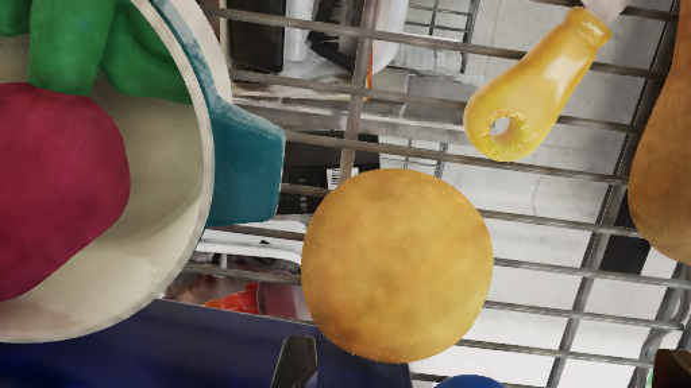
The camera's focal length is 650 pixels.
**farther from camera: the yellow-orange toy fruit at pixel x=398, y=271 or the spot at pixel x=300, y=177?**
The spot at pixel x=300, y=177.

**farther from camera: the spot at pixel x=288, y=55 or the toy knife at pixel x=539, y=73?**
The spot at pixel x=288, y=55.

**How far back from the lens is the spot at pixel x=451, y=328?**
0.199 metres.

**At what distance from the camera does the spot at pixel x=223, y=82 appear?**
0.204 metres.

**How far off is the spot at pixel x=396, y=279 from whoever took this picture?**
0.187 metres.

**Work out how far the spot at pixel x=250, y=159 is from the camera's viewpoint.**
0.179 metres.

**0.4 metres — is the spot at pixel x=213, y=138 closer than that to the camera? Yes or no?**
Yes.

